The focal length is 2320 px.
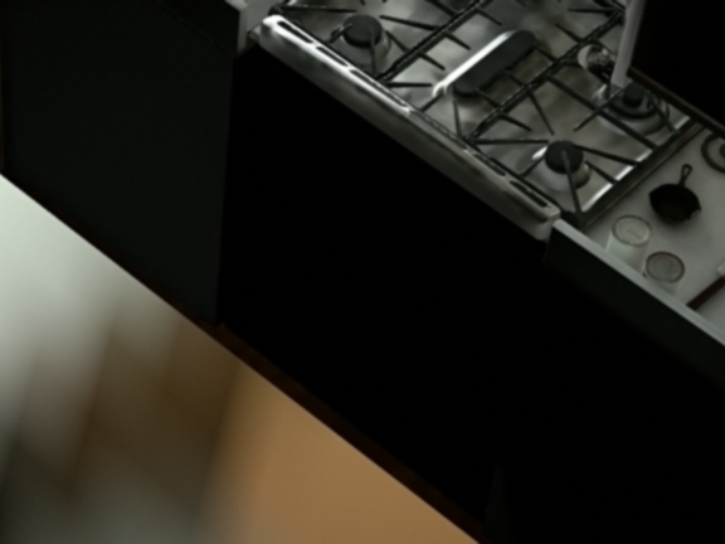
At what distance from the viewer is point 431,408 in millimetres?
4813

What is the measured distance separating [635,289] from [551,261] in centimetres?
18.8

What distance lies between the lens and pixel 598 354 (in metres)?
4.274

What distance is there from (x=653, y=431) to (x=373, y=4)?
1049mm

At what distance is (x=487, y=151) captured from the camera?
4.435 m

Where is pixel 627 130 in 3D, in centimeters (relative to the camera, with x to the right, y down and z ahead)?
(50.3, -26.9, 440.1)

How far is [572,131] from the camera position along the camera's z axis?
14.731 ft

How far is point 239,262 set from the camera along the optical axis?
500.7 cm

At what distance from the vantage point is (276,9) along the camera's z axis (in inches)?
177.76

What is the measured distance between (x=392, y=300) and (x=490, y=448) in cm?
37.1

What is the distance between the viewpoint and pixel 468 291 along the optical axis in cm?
448.4

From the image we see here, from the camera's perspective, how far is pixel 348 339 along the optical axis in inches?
192.21

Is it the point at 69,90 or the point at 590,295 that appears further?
the point at 69,90

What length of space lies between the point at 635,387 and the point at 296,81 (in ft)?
2.932

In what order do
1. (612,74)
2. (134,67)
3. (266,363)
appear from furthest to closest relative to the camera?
(266,363), (134,67), (612,74)

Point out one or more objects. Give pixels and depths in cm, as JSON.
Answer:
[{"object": "can", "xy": [661, 275], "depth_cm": 408.8}]

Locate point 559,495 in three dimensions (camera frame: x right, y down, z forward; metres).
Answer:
(0.393, 0.446, 4.626)

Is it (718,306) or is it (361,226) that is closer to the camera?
(718,306)
